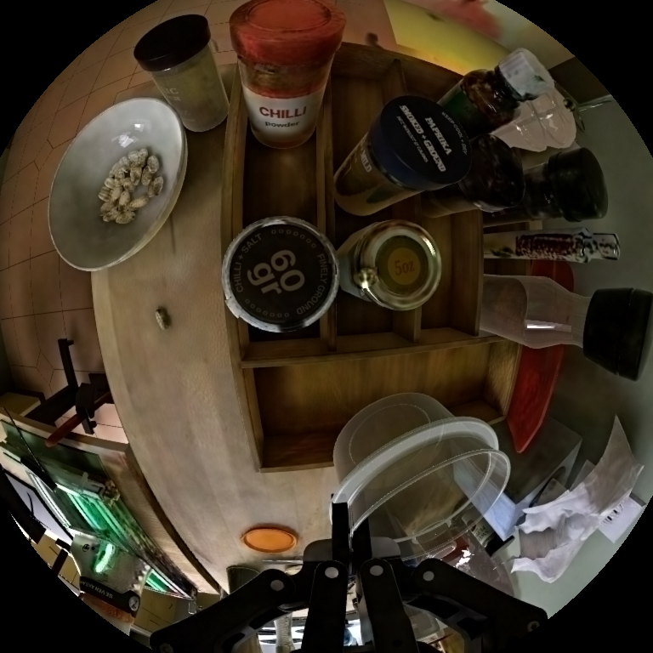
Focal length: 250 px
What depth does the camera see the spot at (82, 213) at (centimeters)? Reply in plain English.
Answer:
I'd say 13.4 centimetres.
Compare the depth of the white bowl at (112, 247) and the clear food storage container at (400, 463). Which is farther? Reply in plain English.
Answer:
That's the white bowl.
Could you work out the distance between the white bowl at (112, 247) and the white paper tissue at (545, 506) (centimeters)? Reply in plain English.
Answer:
About 42.3 centimetres.
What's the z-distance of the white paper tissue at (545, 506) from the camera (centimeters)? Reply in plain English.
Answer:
11.6 centimetres from the camera.
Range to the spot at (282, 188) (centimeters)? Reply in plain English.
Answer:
The depth is 17.6 centimetres.
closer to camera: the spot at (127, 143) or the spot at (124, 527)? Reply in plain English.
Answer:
The spot at (127, 143), it seems.
